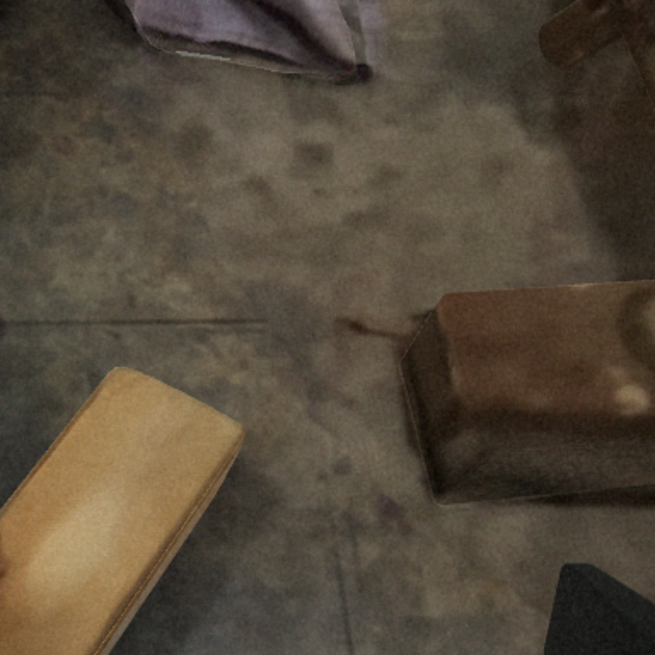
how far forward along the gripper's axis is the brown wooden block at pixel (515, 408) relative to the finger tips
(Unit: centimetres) about 26.7 centimetres
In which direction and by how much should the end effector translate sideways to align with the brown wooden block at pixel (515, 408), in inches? 5.1 inches to the right
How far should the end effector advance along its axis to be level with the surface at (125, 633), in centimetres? about 22.6 centimetres
